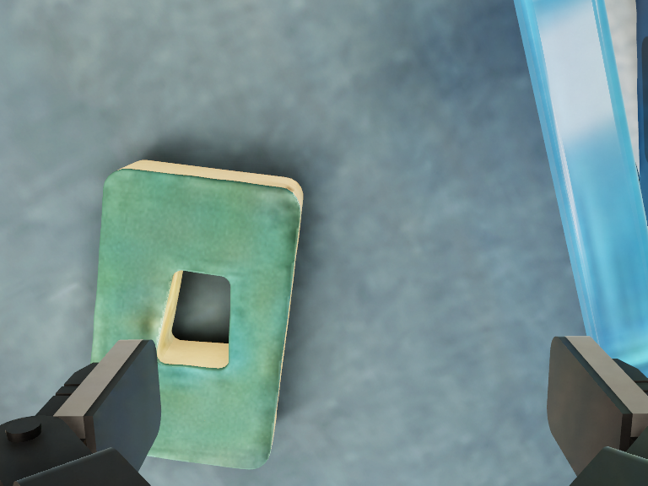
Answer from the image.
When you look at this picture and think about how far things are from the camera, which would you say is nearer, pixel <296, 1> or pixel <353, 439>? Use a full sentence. Of pixel <296, 1> and pixel <353, 439>, the camera is closer to pixel <296, 1>.
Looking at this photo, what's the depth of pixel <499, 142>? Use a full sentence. Pixel <499, 142> appears at a camera distance of 0.257 m.
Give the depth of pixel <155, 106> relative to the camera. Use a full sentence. In this image, the depth of pixel <155, 106> is roughly 0.254 m.
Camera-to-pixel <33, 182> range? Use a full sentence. The image puts pixel <33, 182> at a depth of 0.261 m.
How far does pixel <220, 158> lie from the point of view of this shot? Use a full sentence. Pixel <220, 158> sits 0.259 m from the camera.
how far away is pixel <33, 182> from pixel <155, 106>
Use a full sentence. A string stretched from pixel <155, 106> to pixel <33, 182> would measure 0.057 m.
